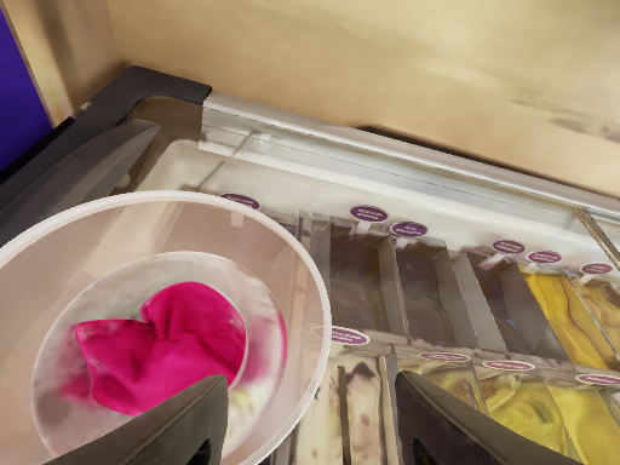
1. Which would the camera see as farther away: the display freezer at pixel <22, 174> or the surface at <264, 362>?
Of the two, the display freezer at pixel <22, 174> and the surface at <264, 362>, the farther is the display freezer at pixel <22, 174>.
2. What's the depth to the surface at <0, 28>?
In camera coordinates, the surface at <0, 28> has a depth of 10.9 inches.
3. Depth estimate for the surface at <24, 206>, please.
Relative to the camera, the surface at <24, 206> sits at a depth of 8.5 inches.
